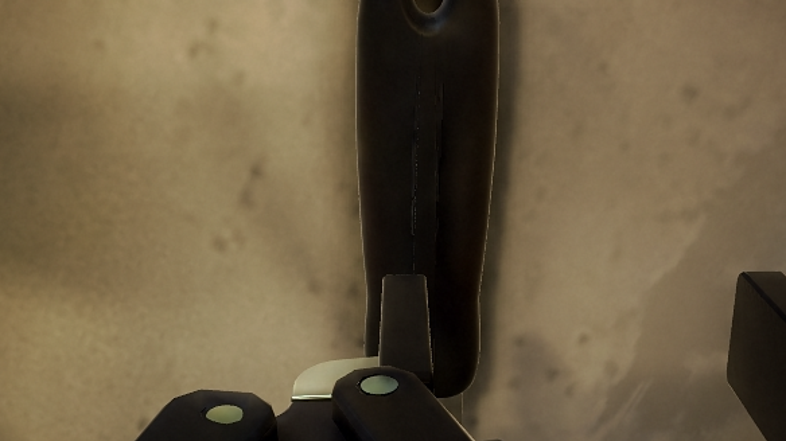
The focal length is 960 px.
For alignment with the spot at pixel (670, 0), the direction of travel is right.
Counting only the direction the gripper points, the spot at pixel (490, 331) is ahead of the jaw tips by 67 mm.
The three-part move needed to put the fingertips on the spot at pixel (14, 382) is 131 mm to the left, 49 mm down and 70 mm forward.
